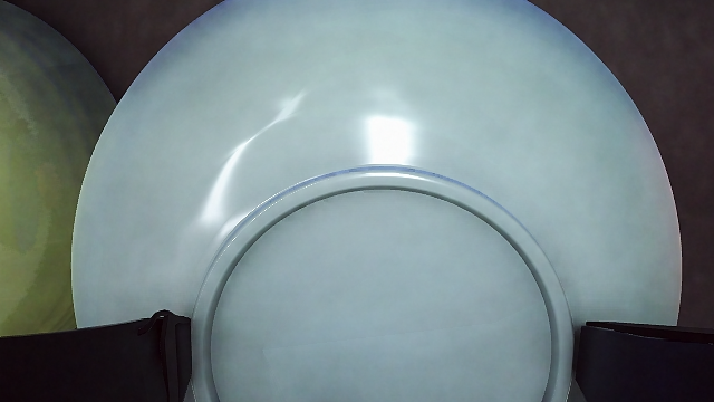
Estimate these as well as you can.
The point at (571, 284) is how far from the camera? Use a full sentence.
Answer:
The distance from the camera to the point at (571, 284) is 9.7 centimetres.
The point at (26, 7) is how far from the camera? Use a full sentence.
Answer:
The distance from the camera to the point at (26, 7) is 22.8 centimetres.
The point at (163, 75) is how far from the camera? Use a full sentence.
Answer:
The distance from the camera to the point at (163, 75) is 11.2 centimetres.
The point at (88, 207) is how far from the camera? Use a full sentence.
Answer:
The distance from the camera to the point at (88, 207) is 11.4 centimetres.
